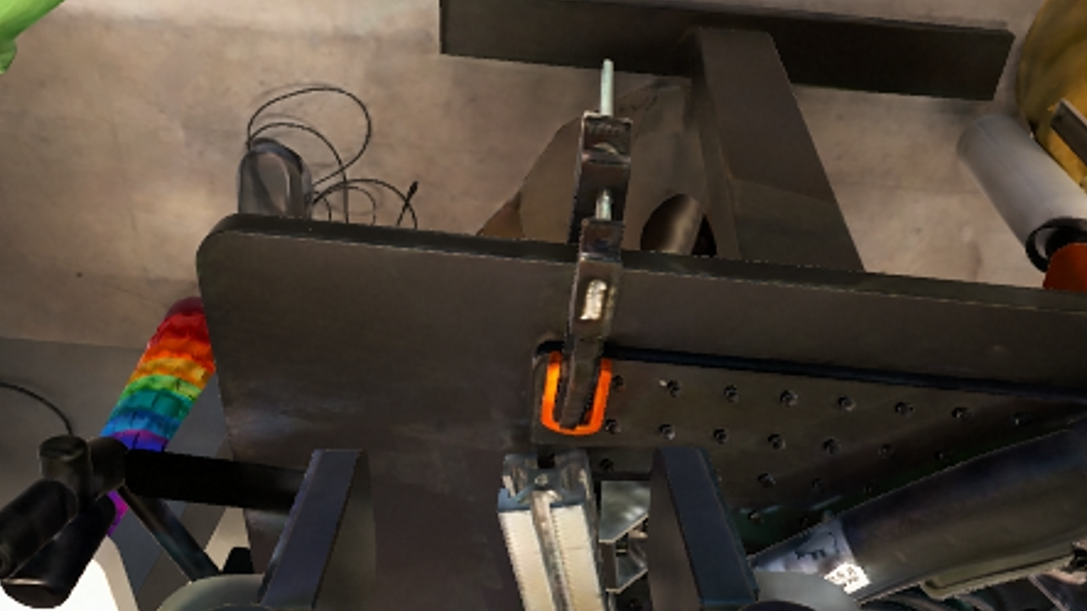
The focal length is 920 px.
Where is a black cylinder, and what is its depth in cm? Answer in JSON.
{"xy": [963, 541], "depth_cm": 39.3}
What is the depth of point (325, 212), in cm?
119.5
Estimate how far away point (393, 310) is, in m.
0.42
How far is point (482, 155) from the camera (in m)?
1.13
